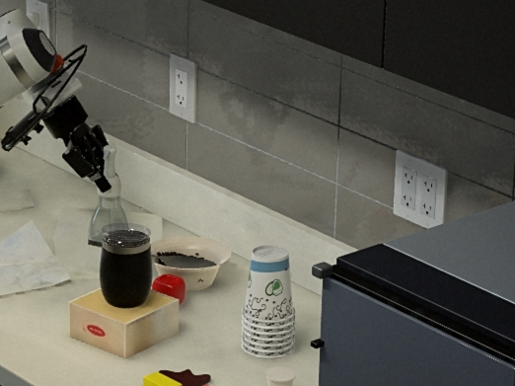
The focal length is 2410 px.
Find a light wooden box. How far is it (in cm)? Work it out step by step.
Pixel: (96, 328)
Opposite edges: (68, 322), (178, 325)
Apparent size = √((178 - 68)² + (325 - 322)²) = 110 px
Real size ≈ 18.2 cm
Depth = focal length · real size / apparent size = 2410 · 18.2 / 110 = 398.7 cm
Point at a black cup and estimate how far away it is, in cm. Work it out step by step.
Pixel: (128, 288)
Opposite edges: (99, 272), (152, 272)
Apparent size = 152 - 99 = 53 px
Real size ≈ 8.6 cm
Depth = focal length · real size / apparent size = 2410 · 8.6 / 53 = 391.1 cm
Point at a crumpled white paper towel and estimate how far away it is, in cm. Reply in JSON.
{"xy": [37, 265], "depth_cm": 422.6}
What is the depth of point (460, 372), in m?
2.999
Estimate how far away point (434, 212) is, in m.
3.894
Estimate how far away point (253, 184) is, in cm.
425.9
